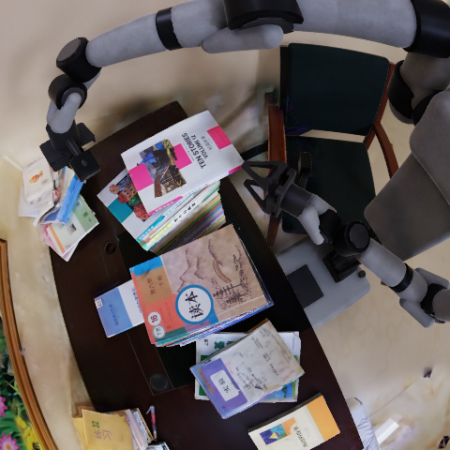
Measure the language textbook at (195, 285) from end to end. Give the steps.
True span ≈ 25.7 cm
Opposite edges: (140, 310), (249, 263)
Span in pixels = sqrt((249 - 140)^2 + (310 - 263)^2) = 119 px
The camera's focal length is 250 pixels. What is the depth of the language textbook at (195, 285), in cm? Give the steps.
Distance = focal length * true span / span in pixels = 250 * 25.7 / 119 = 54.0 cm
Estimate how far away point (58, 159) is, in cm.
39.1
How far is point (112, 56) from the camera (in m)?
0.28
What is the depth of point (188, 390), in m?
0.63
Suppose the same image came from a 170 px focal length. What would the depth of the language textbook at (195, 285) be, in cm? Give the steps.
Distance = focal length * true span / span in pixels = 170 * 25.7 / 119 = 36.7 cm
